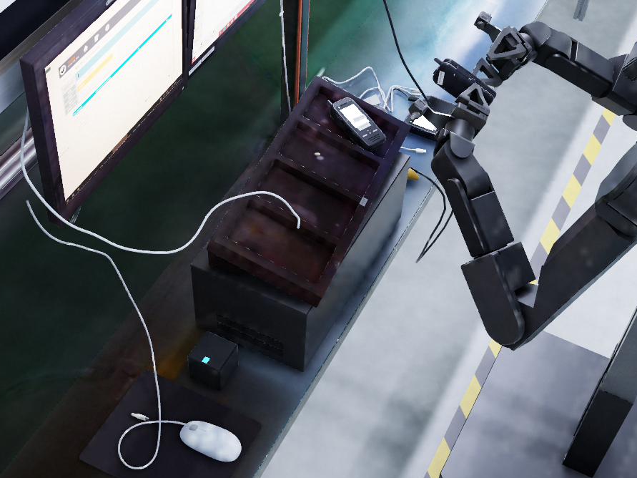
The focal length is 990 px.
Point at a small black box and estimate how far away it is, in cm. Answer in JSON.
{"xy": [203, 363], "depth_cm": 182.5}
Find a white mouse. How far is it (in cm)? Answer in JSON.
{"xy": [203, 441], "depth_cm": 176.7}
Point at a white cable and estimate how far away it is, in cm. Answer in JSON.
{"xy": [259, 192], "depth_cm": 175.8}
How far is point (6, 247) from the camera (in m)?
2.059
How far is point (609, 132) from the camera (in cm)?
363.8
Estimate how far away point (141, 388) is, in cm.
186.2
